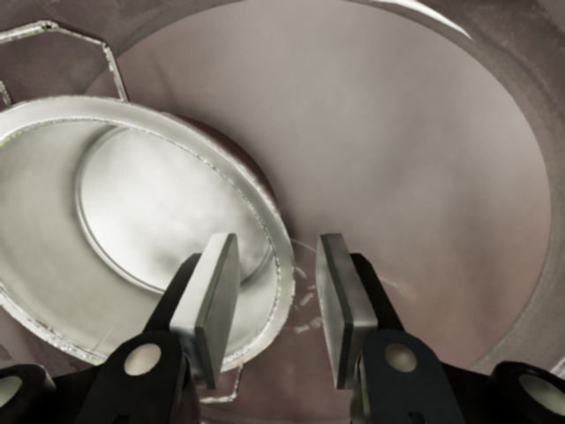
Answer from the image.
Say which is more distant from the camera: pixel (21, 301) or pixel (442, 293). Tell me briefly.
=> Pixel (442, 293), I'd say.
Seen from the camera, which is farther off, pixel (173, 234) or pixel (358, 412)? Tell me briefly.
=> Pixel (173, 234) is further away.
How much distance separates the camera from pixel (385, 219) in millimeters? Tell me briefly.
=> Approximately 104 millimetres.
